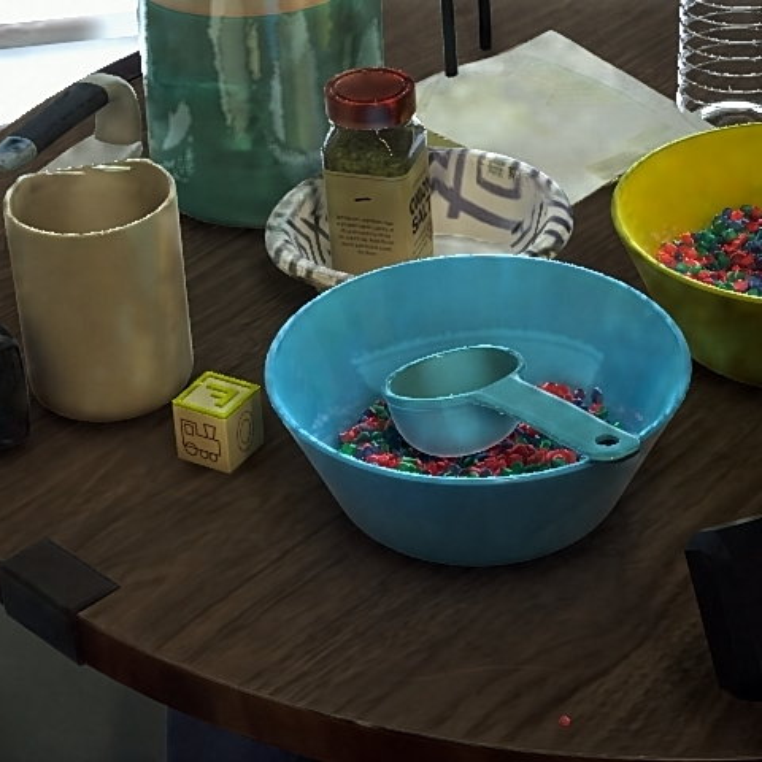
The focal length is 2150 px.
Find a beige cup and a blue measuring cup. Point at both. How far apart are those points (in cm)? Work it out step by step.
Beige cup: pixel (92, 250), depth ≈ 94.2 cm
Blue measuring cup: pixel (465, 386), depth ≈ 94.8 cm
Gap in the image plane ≈ 17.4 cm
Depth gap = 94.8 - 94.2 = 0.6 cm
Distance = √(gap in the image plane² + depth gap²) = √(17.4² + 0.6²) = 17.4 cm
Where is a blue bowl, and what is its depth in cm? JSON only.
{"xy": [307, 359], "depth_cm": 93.6}
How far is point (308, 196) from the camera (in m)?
1.096
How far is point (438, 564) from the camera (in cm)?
89.3
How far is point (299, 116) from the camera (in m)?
1.106
